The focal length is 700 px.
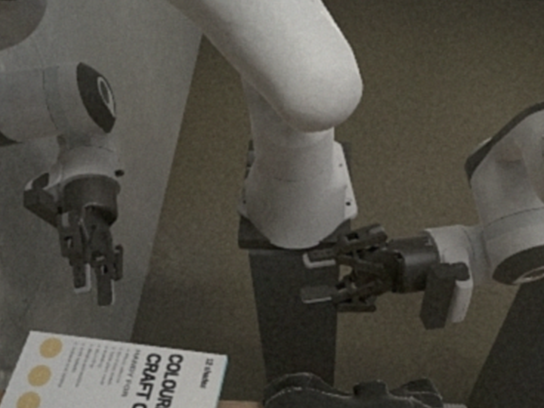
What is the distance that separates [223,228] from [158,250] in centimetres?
20.9

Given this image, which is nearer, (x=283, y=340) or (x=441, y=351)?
(x=283, y=340)

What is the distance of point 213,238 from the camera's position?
2151 millimetres

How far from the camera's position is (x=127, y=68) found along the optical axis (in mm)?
1851

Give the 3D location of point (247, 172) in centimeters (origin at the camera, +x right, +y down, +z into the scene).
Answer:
(-3.6, -4.7, 105.1)

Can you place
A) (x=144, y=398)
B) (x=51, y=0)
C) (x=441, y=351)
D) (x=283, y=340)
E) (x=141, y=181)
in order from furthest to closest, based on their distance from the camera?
(x=141, y=181), (x=441, y=351), (x=51, y=0), (x=283, y=340), (x=144, y=398)

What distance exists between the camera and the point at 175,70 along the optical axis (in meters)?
2.35

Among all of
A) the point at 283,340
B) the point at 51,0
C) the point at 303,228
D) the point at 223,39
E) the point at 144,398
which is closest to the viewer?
the point at 223,39

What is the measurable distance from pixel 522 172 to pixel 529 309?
53.3 cm

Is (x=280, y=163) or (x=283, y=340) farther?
(x=283, y=340)

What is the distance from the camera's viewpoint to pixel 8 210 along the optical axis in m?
1.23

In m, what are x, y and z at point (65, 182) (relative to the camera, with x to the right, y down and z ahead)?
(-0.290, -0.030, 1.001)

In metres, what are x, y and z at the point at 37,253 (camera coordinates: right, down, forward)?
(-0.444, 0.095, 1.346)

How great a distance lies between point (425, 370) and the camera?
1.85 metres

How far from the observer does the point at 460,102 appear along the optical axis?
2.46m

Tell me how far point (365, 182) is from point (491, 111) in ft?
1.81

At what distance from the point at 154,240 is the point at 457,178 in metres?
0.99

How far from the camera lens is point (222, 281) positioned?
2.06 metres

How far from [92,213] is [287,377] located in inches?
14.01

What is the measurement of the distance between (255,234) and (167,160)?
1288 mm

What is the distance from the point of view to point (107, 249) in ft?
3.25

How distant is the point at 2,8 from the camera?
2.411 ft
